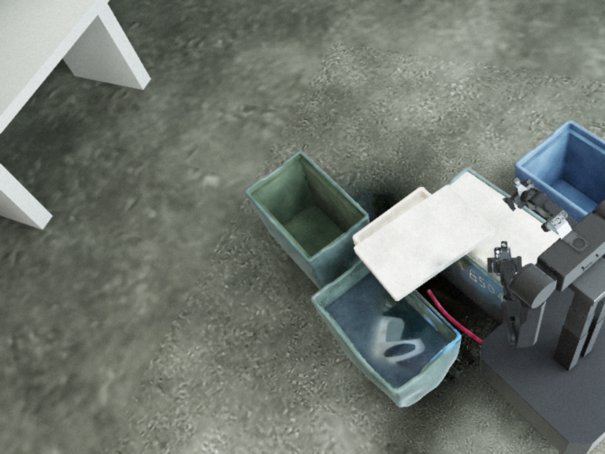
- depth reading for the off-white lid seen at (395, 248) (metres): 2.91
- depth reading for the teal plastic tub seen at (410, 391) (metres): 2.69
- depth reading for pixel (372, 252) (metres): 2.92
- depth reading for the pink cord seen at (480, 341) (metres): 3.11
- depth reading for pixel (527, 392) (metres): 2.72
